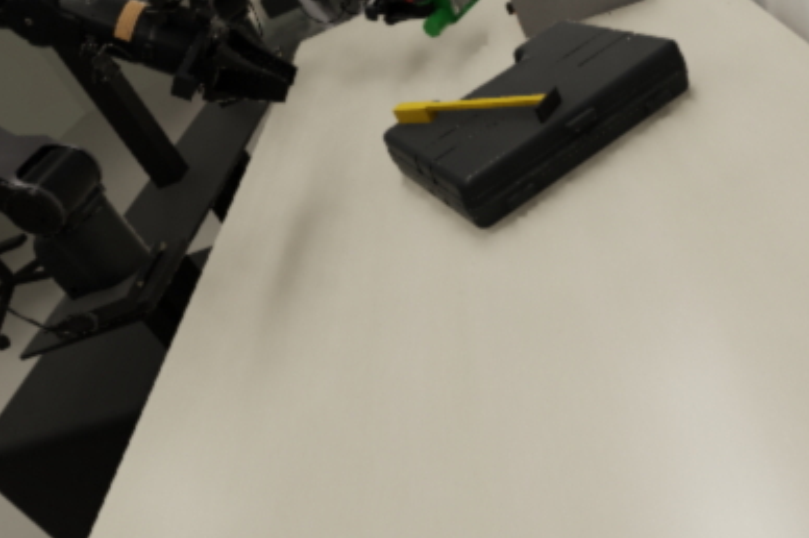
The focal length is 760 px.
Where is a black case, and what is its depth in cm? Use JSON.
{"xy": [505, 169], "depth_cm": 69.0}
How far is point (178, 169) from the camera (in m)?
1.138
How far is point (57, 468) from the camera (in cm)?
119.6
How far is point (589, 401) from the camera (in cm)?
49.4
